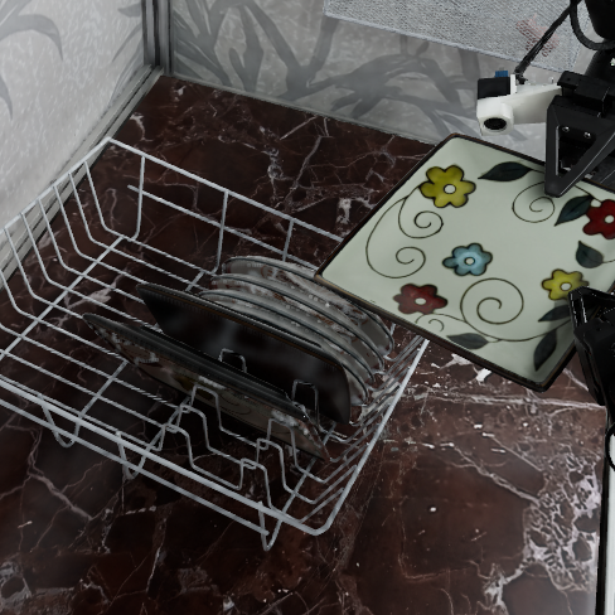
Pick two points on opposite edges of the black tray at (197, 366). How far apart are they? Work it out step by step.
True span ≈ 22.0 cm
Edge pixels: (85, 322), (317, 433)
Span in pixels = √((317 - 85)² + (433 - 322)²) = 257 px
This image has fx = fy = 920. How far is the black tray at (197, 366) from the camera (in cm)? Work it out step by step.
Distance from the camera = focal length × true span / span in pixels = 920 × 22.0 / 257 = 78.8 cm
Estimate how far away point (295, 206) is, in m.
1.22
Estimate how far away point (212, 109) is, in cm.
132.9
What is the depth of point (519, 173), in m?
0.80
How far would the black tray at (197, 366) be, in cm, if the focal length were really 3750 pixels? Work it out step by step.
Distance from the camera = focal length × true span / span in pixels = 3750 × 22.0 / 257 = 321.0 cm
